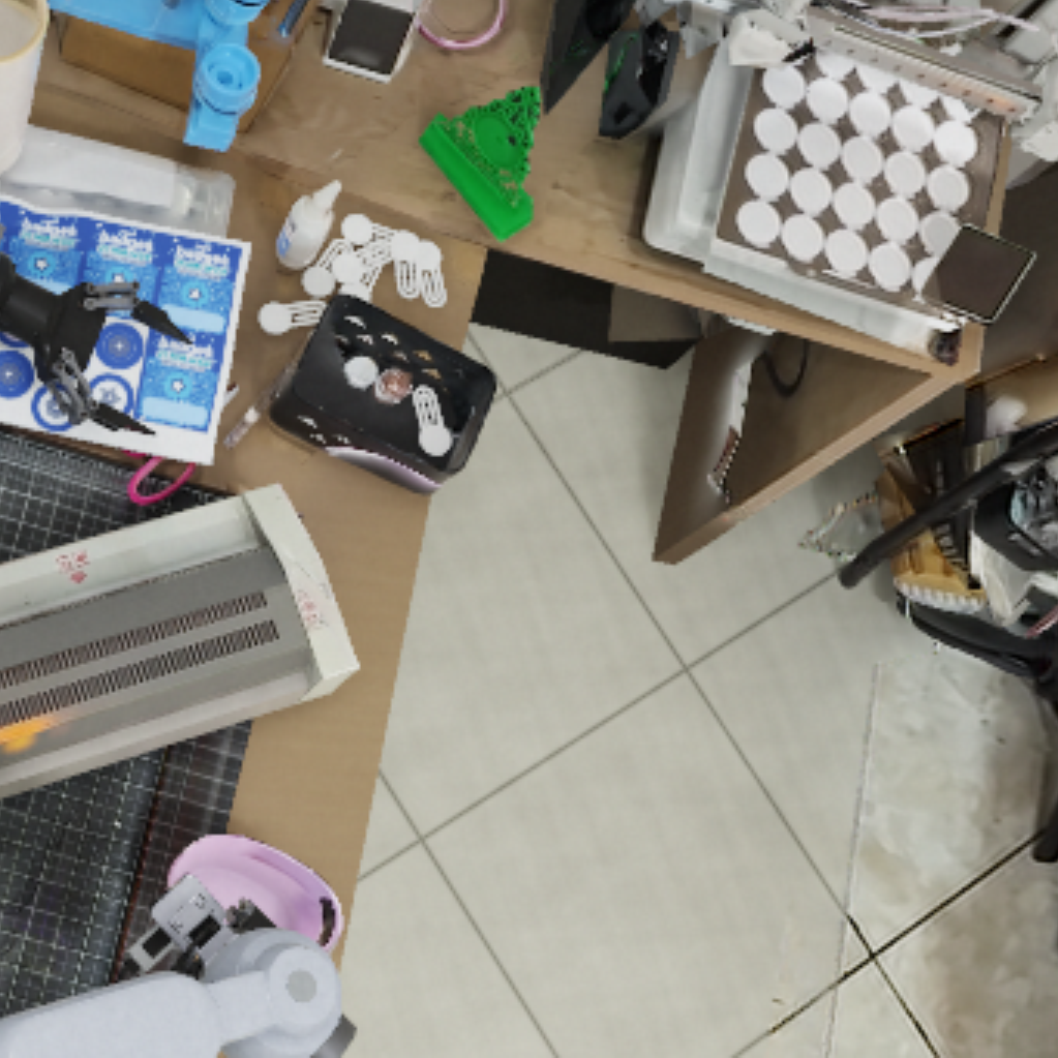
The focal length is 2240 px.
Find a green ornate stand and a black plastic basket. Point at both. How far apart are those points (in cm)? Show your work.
Green ornate stand: at (497, 172), depth ≈ 214.1 cm
Black plastic basket: at (345, 420), depth ≈ 209.9 cm
Offset in the image plane ≈ 28.0 cm
Depth offset = 214.1 - 209.9 = 4.2 cm
Straight-line distance = sqrt(offset in the image plane^2 + depth offset^2) = sqrt(28.0^2 + 4.2^2) = 28.3 cm
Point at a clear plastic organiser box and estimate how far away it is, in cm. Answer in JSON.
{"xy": [54, 172], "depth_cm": 204.8}
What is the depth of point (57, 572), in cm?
192.6
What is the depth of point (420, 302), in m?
2.157
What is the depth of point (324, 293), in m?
2.133
